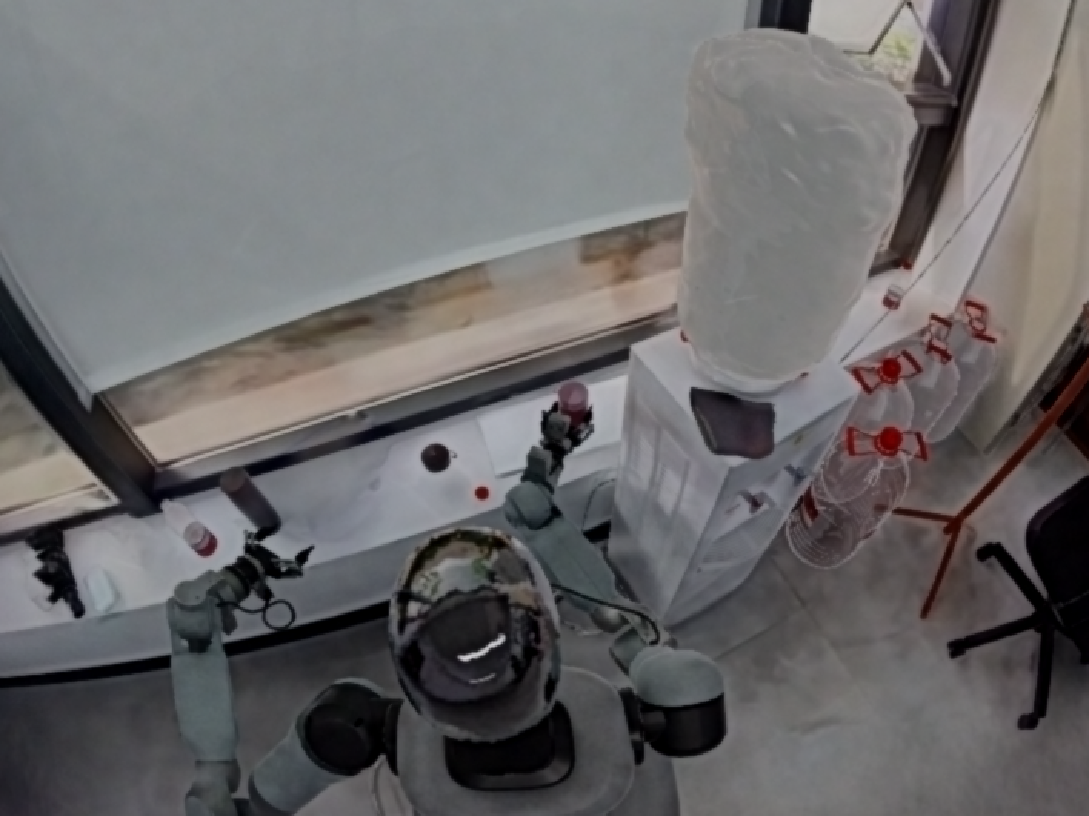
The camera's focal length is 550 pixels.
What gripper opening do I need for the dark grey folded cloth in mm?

117 millimetres.

